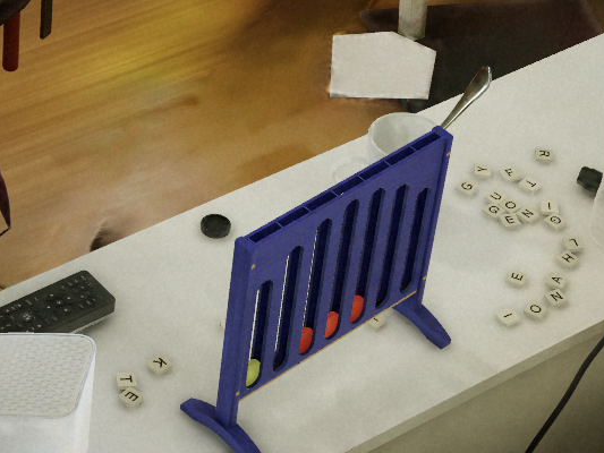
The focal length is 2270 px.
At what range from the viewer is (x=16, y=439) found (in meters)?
1.875

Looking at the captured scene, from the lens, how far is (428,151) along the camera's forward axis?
6.930 feet

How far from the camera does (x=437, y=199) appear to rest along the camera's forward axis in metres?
2.172

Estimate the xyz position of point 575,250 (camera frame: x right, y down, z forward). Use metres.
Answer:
(0.288, 0.026, 2.395)

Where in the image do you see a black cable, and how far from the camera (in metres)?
(568, 395), 2.284 metres

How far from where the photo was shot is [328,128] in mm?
3481

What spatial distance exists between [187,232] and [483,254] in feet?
1.017

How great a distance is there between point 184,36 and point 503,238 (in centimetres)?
131.5

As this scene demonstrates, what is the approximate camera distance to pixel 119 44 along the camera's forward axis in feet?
11.747

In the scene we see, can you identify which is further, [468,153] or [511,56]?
[511,56]

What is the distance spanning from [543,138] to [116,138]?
1.034 meters

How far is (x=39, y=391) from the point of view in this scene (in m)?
1.880

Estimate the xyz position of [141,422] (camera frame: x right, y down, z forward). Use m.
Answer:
(-0.152, 0.186, 2.145)

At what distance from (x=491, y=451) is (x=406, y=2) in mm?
1382

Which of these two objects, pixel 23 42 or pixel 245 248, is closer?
pixel 245 248

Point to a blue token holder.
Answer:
(394, 228)

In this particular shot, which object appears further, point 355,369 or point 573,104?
point 573,104

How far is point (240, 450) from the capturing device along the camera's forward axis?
2116 millimetres

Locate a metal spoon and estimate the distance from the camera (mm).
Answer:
[482, 86], 2336 mm

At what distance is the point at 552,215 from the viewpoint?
242.9 centimetres
